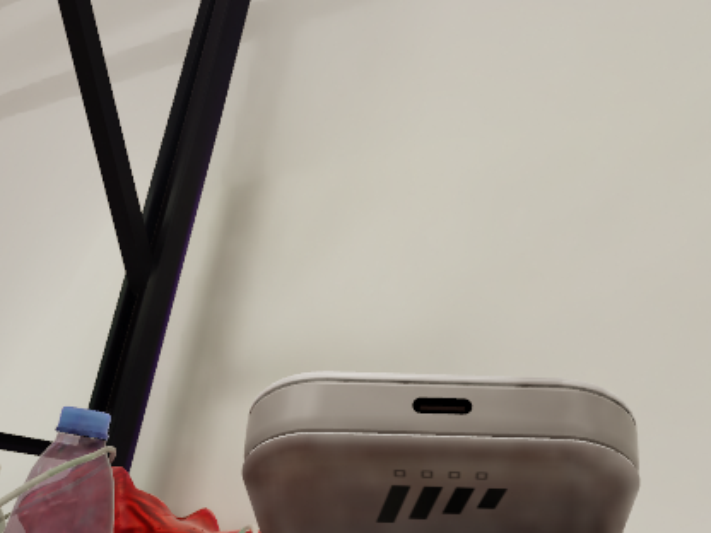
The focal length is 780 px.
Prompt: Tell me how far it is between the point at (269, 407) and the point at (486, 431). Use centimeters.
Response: 3.3 cm

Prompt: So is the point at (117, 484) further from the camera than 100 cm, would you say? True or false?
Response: False

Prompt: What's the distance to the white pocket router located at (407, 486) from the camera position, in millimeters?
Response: 114 mm

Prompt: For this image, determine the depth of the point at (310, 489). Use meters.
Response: 0.117 m

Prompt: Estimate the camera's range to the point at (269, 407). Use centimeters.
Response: 11.8 cm

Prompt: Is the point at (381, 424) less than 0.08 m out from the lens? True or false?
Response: False

